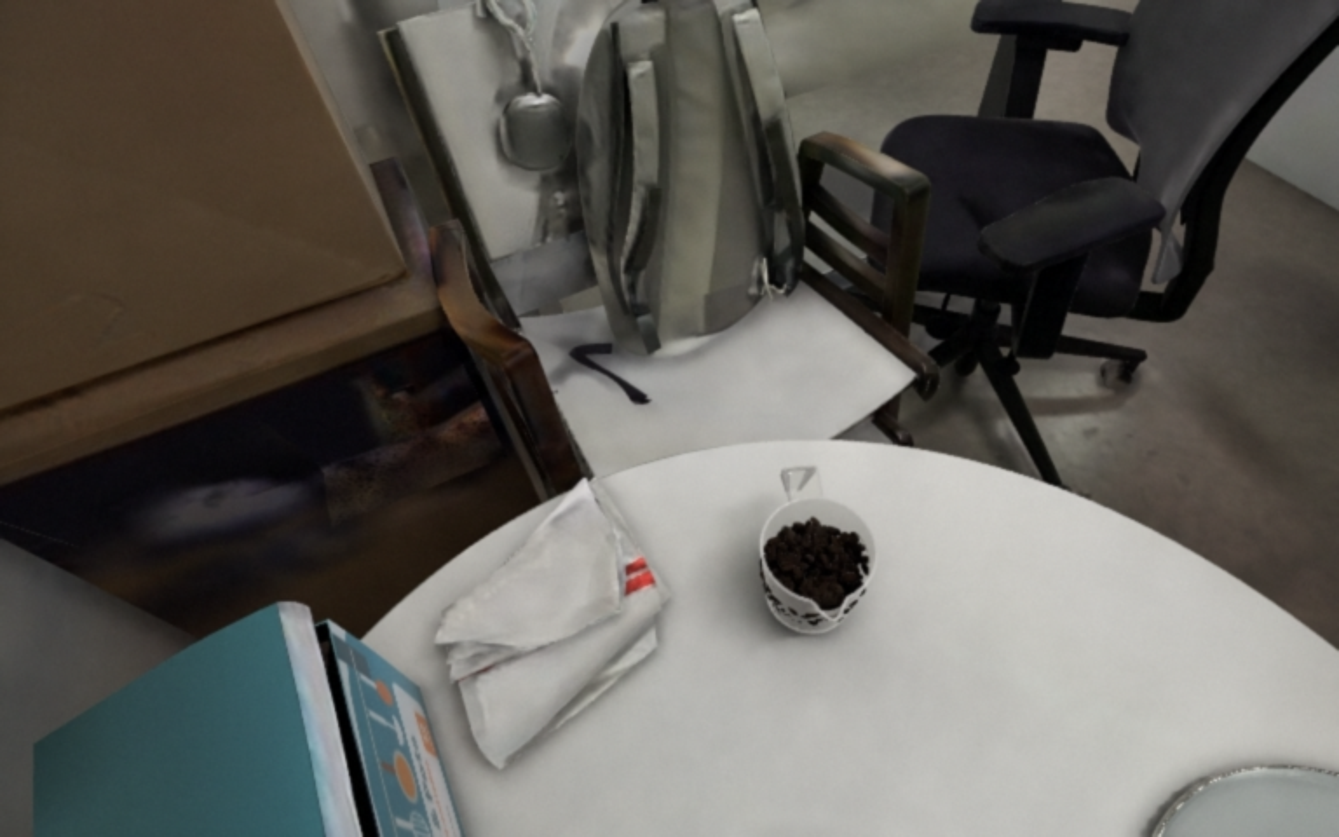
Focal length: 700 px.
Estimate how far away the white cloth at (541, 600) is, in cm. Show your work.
True size ≈ 15.7 cm
Opposite edges: (455, 681), (615, 531)
Size in the image = √((615 - 455)² + (681 - 531)²) = 219 px
Depth = focal length × true size / size in the image = 700 × 15.7 / 219 = 50.2 cm
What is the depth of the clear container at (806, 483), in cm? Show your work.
True size ≈ 10.4 cm
Opposite edges: (793, 629), (834, 500)
Size in the image = √((834 - 793)² + (629 - 500)²) = 135 px
Depth = focal length × true size / size in the image = 700 × 10.4 / 135 = 53.9 cm
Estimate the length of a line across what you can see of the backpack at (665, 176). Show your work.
True size ≈ 26.6 cm
Opposite edges: (579, 187), (796, 160)
Size in the image = √((796 - 579)² + (187 - 160)²) = 219 px
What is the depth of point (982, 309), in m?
1.42
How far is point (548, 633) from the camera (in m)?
0.51
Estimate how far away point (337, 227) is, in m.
0.72
